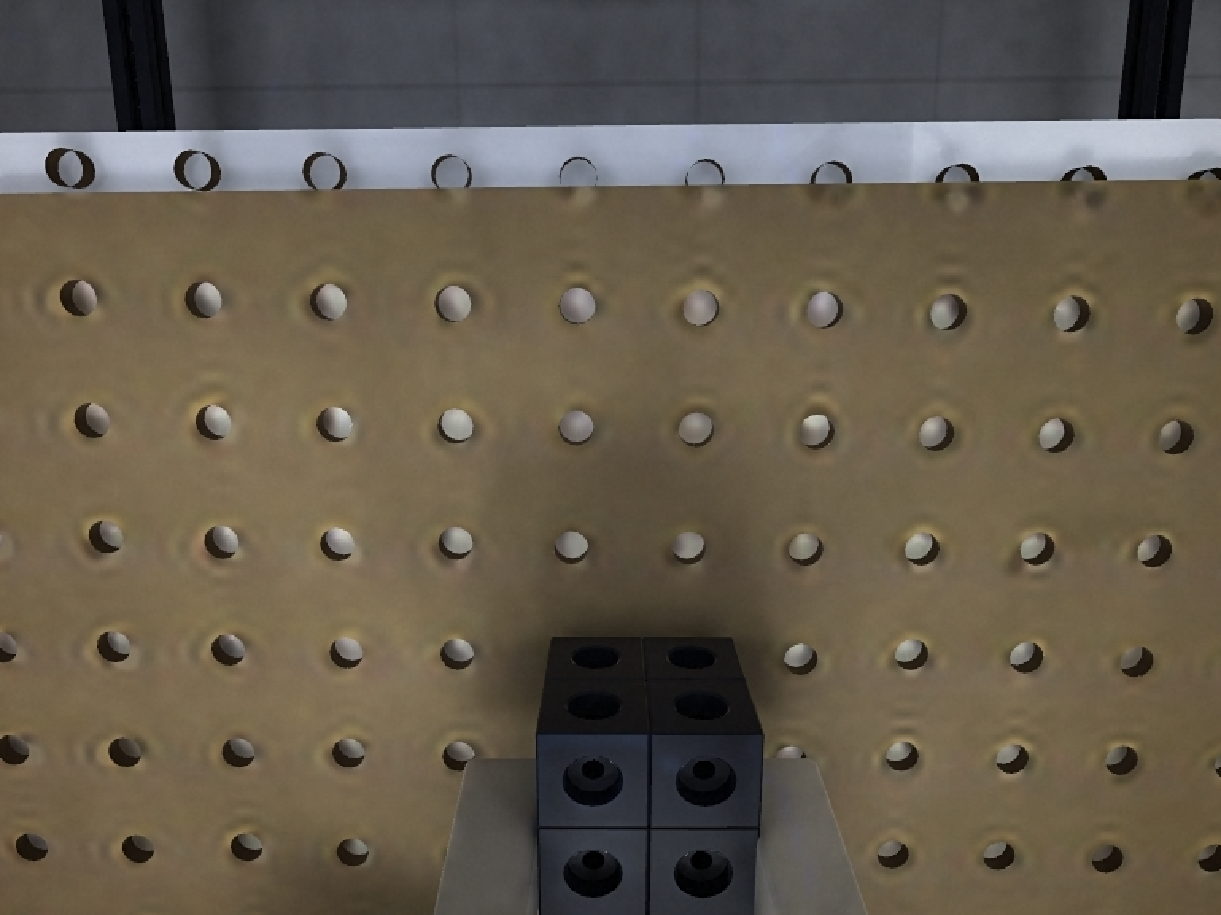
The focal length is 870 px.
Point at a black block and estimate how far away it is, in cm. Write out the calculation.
Location: (619, 807)
Edge pixels: (536, 776), (762, 776)
Size in the image = 762 − 536 = 226 px
Actual size ≈ 3.9 cm
Distance = focal length × actual size ÷ size in the image = 870 × 3.9 ÷ 226 = 15.0 cm
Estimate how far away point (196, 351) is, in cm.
17.9
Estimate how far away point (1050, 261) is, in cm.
17.6
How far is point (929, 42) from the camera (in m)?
1.091
